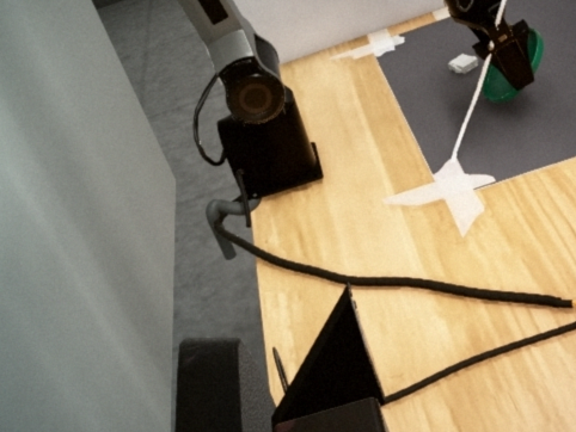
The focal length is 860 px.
Of the spot at 132,431 and the spot at 163,178, is the latter farther from the camera? (Y/N) Answer: Y
Measure the spot at 74,405 to the spot at 175,240, straight line. Tell me briefly. Answer: roughly 1.01 meters
quick check: the spot at 74,405 or the spot at 175,240 closer to cam? Tell me briefly. Answer: The spot at 74,405 is nearer.
Between the spot at 184,300 and the spot at 163,178, how far is it? Tell me briefly. Answer: Around 0.45 meters.
